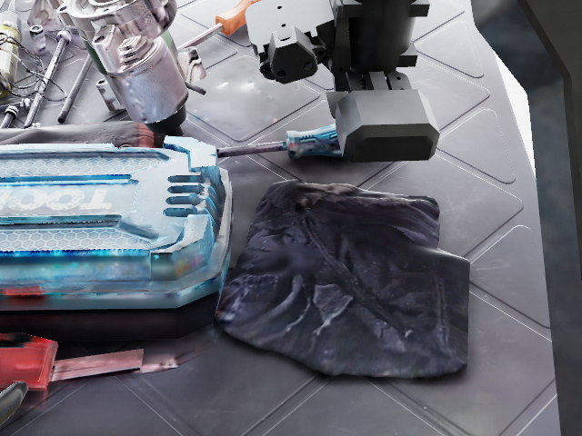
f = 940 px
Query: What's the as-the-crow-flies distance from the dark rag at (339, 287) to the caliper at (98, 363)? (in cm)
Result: 15.6 centimetres
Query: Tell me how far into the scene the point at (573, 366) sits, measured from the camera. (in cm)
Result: 31.5 centimetres
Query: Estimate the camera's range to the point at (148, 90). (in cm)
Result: 65.9 centimetres
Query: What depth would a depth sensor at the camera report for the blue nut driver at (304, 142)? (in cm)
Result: 70.7 centimetres
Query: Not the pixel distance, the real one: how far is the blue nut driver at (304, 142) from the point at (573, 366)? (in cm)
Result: 41.4 centimetres
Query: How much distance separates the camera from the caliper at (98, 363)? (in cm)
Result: 56.1 centimetres
